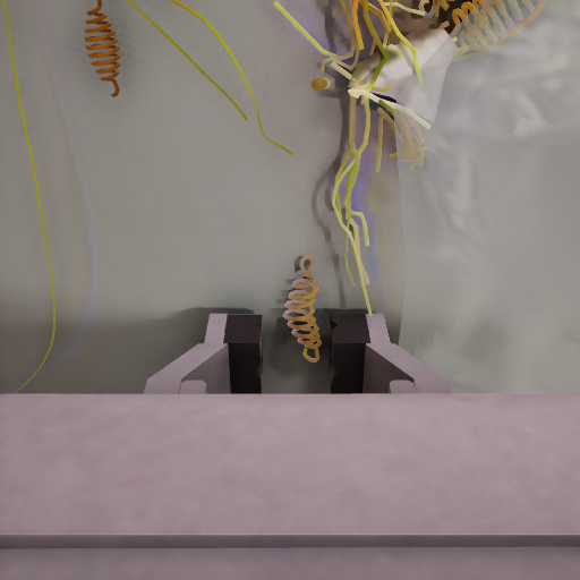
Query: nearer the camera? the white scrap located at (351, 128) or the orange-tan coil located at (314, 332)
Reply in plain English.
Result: Measured from the camera, the closer of the white scrap located at (351, 128) and the orange-tan coil located at (314, 332) is the white scrap.
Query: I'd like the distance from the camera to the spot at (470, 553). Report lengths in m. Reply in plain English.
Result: Measured from the camera, the spot at (470, 553) is 0.109 m away.
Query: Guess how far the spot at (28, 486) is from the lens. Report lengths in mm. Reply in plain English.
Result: Measured from the camera, the spot at (28, 486) is 118 mm away.
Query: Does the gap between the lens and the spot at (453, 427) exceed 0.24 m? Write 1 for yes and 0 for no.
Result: 0
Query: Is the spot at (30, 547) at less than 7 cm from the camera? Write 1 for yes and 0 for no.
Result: 0
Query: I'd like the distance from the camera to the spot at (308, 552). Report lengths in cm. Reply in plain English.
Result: The spot at (308, 552) sits 11.0 cm from the camera.
